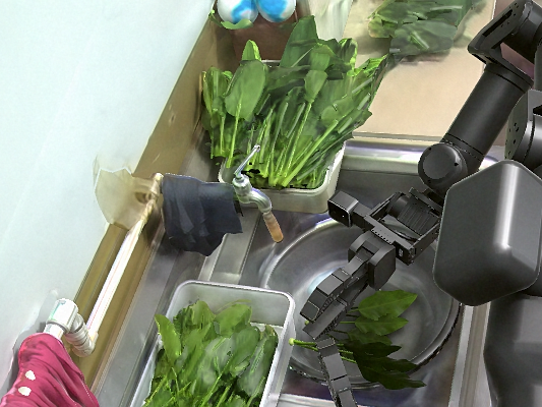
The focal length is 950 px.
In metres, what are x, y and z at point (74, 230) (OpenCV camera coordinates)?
(-0.285, 0.039, 1.382)

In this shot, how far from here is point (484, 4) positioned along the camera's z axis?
204.5 cm

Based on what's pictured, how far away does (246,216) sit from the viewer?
1811 millimetres

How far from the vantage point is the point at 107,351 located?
1502 mm

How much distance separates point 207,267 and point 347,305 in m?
0.34

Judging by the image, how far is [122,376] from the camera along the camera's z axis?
4.915ft

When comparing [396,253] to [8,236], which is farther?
[396,253]

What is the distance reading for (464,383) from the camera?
4.937ft

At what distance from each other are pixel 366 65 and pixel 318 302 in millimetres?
600

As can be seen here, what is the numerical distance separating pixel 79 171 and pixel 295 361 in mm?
563

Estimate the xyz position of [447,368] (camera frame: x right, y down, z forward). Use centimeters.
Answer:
(33.7, 31.5, 179.7)

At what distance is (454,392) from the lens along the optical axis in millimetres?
1499

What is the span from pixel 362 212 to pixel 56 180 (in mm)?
500

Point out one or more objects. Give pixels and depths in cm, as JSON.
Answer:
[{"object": "dark cloth", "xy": [196, 213], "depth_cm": 157.5}, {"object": "white water pipes", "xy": [85, 334], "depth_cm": 132.8}, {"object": "greens", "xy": [311, 112], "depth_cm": 169.2}]

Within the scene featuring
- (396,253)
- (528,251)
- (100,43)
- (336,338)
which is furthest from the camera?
(336,338)

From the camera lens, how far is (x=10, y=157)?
3.972ft

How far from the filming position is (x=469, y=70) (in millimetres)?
1925

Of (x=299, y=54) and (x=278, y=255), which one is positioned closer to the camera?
(x=299, y=54)
